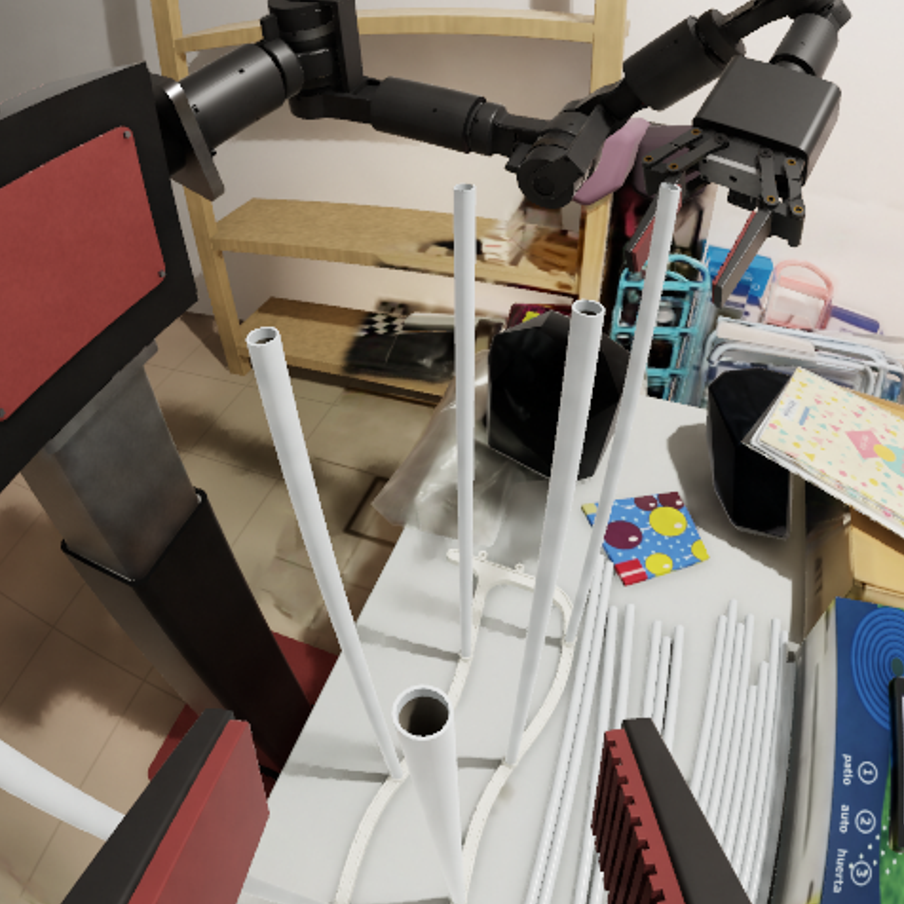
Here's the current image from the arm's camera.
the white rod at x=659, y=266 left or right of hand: right
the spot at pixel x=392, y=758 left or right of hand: left
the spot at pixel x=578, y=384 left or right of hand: right
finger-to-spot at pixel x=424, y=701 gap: 25 millimeters
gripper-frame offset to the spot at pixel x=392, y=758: 59 millimeters left, 284 millimeters down, 336 millimeters forward
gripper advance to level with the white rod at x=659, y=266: 267 millimeters
